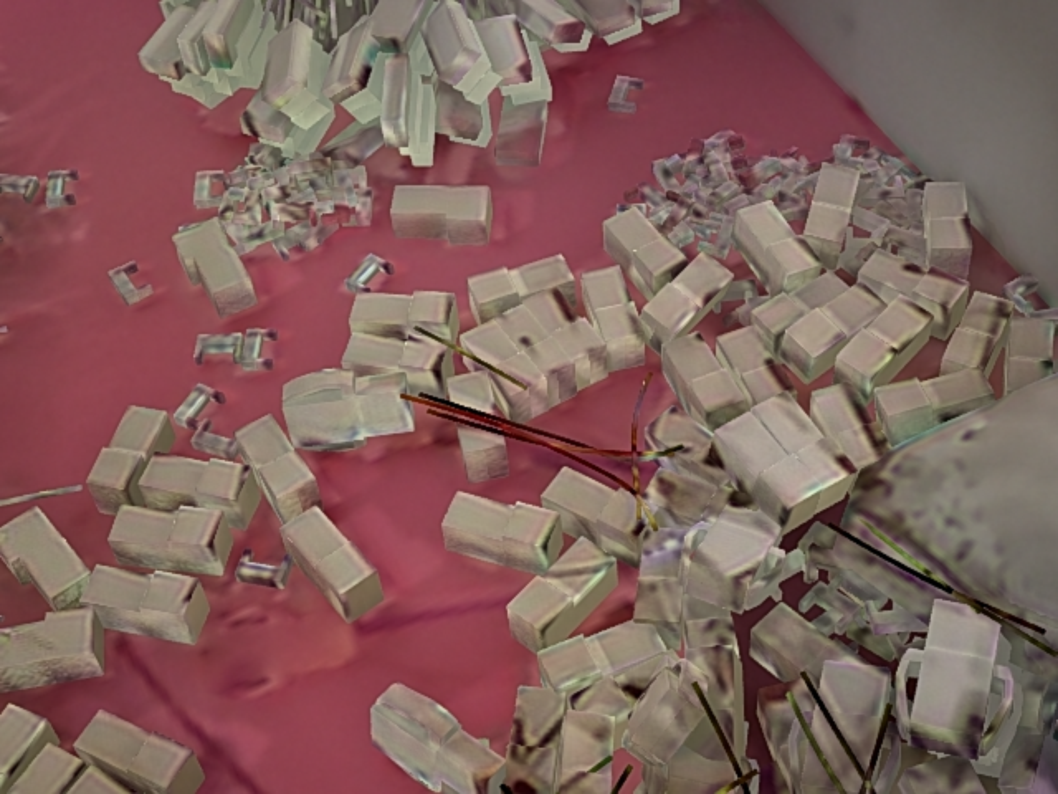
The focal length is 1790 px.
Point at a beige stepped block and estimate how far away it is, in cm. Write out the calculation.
Location: (164, 604)
Endpoints: (84, 590), (208, 613)
Size in the image = √((208 - 84)² + (613 - 590)²) = 126 px
True size ≈ 2.7 cm
Distance from the camera = focal length × true size / size in the image = 1790 × 2.7 / 126 = 38.4 cm
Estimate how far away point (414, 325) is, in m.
0.424
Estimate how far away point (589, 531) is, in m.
0.389
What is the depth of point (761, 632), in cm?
36.5
